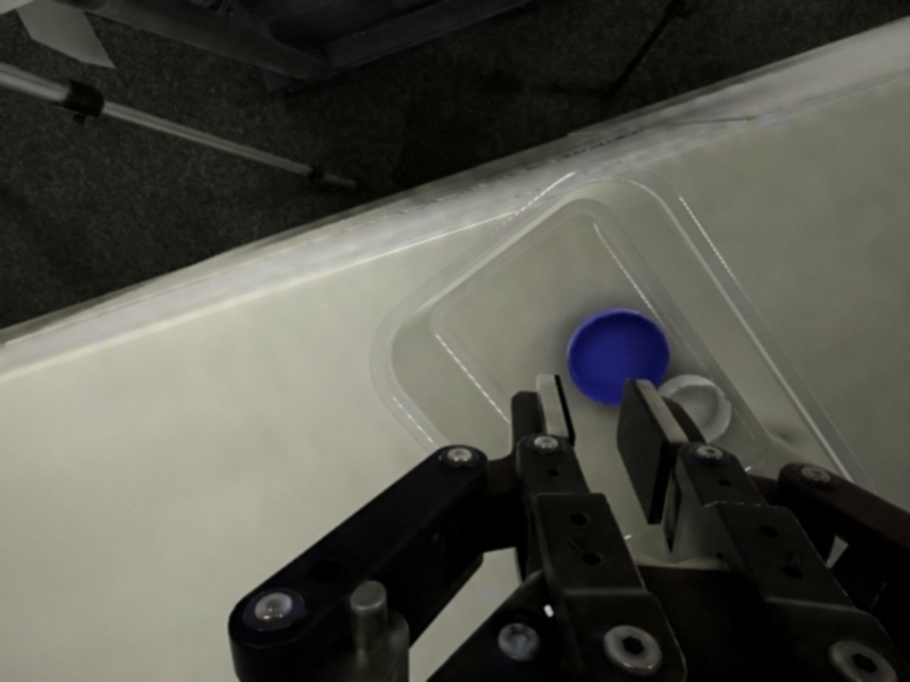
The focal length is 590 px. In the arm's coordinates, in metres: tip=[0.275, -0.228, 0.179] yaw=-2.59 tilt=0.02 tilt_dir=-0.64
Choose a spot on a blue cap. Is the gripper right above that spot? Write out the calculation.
Blue cap: pixel (612, 334)
Spot straight below the gripper: (556, 323)
Offset right in the image: about 0.023 m
Offset up in the image: about -0.003 m
Image right, in the arm's axes = (cos(yaw), sin(yaw)) = (cos(-2.59), sin(-2.59)) = (-0.852, -0.524)
Image up, in the arm's axes = (-sin(yaw), cos(yaw)) = (0.524, -0.852)
Move = offset right * image right + offset up * image up = 0.023 * (-0.852, -0.524) + (-0.003) * (0.524, -0.852) = (-0.021, -0.009) m
Goal = tip + move = (0.275, -0.228) + (-0.021, -0.009) = (0.254, -0.237) m
Distance to move = sqrt((-0.021)^2 + (-0.009)^2) = 0.023 m
Lined up (within 0.02 m)? 0.023 >= 0.02, so no
